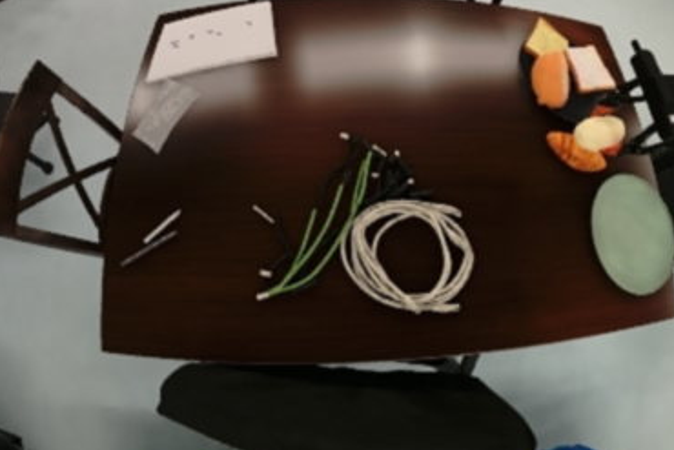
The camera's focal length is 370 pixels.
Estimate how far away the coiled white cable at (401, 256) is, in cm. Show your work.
Real size ≈ 22.4 cm
Edges: (341, 256), (473, 256)
Size in pixels = 473 − 341 = 132 px
Distance from the camera = focal length × real size / size in pixels = 370 × 22.4 / 132 = 62.8 cm
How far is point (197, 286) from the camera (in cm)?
59.4
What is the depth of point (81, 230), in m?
1.334
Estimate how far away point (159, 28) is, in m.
0.724
